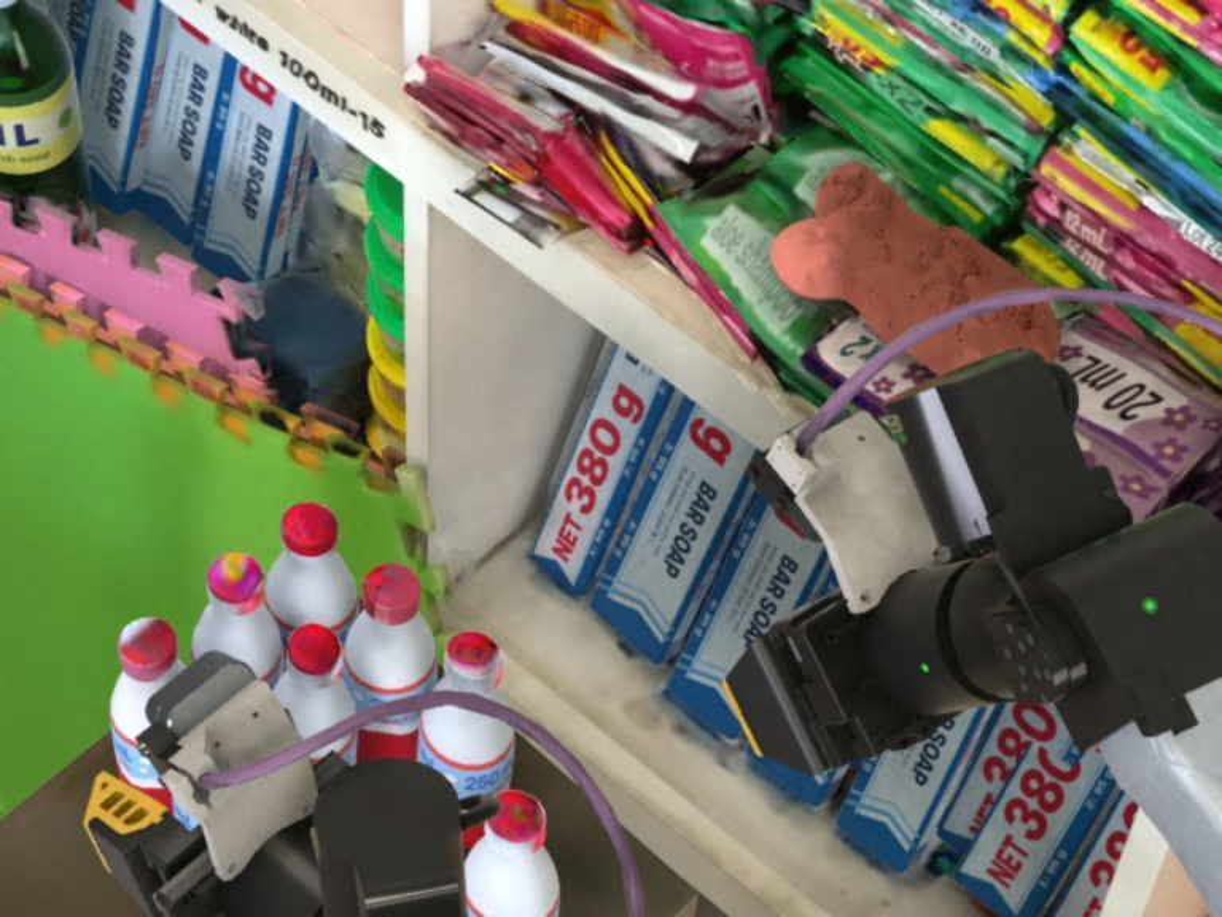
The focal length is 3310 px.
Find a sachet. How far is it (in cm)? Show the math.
Pixel: (568, 172)
Opposite edges: (557, 141), (642, 240)
Apparent span = √((642 - 557)² + (240 - 141)²) = 130 px
Physical span ≈ 6.9 cm
Depth = focal length · physical span / apparent span = 3310 · 6.9 / 130 = 175.7 cm
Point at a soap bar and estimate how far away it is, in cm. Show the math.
Pixel: (1019, 831)
Opposite edges: (996, 800), (1081, 851)
Apparent span = √((1081 - 996)² + (851 - 800)²) = 99 px
Physical span ≈ 6.1 cm
Depth = focal length · physical span / apparent span = 3310 · 6.1 / 99 = 203.9 cm
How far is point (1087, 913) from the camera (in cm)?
205.0
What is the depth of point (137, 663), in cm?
149.6
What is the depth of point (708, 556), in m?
2.124
